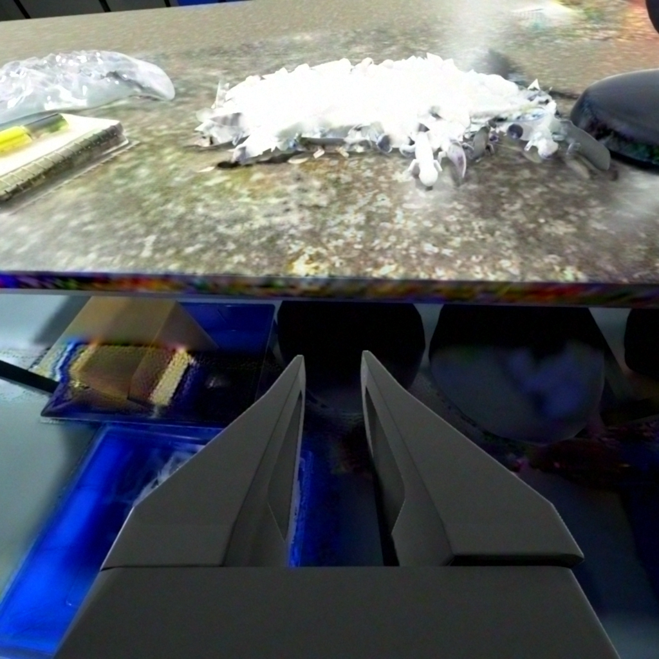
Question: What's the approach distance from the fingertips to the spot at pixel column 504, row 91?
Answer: Along the tool axis, the spot at pixel column 504, row 91 sits beyond the tool tip by 0.260 m.

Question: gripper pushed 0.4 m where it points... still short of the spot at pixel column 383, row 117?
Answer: no

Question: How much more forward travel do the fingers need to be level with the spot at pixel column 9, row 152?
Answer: The approach-axis offset between the TCP and the spot at pixel column 9, row 152 is 0.231 m.

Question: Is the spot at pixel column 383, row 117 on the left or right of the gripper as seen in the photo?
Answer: In the photo, the spot at pixel column 383, row 117 is found to the right of the gripper.

